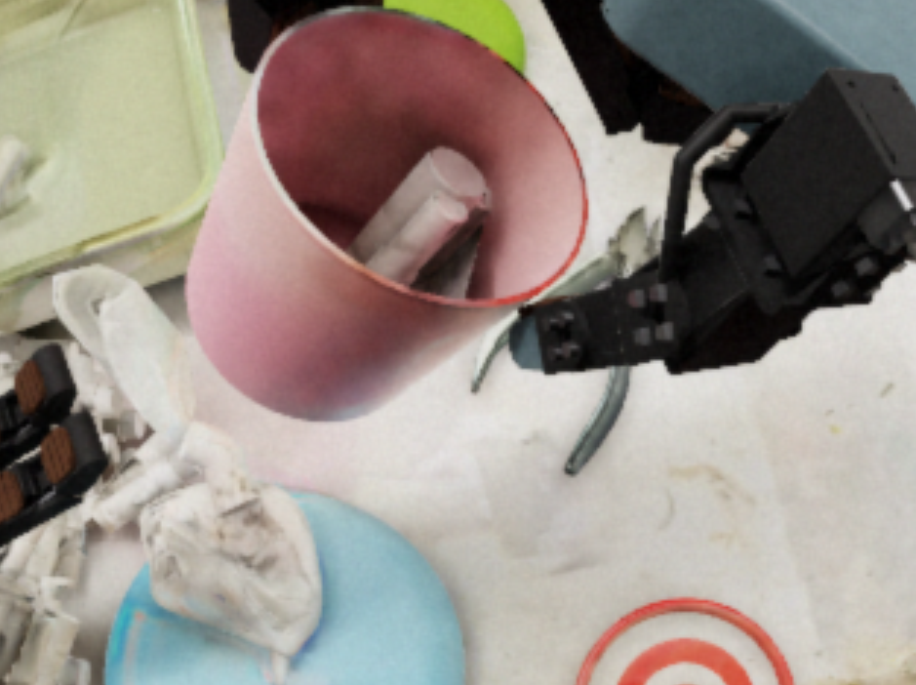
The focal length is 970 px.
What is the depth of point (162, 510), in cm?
46.2
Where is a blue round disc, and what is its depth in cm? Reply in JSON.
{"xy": [393, 607], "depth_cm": 46.5}
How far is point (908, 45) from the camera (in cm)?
16.3
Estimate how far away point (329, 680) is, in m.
0.45
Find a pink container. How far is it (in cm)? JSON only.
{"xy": [288, 294], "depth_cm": 23.9}
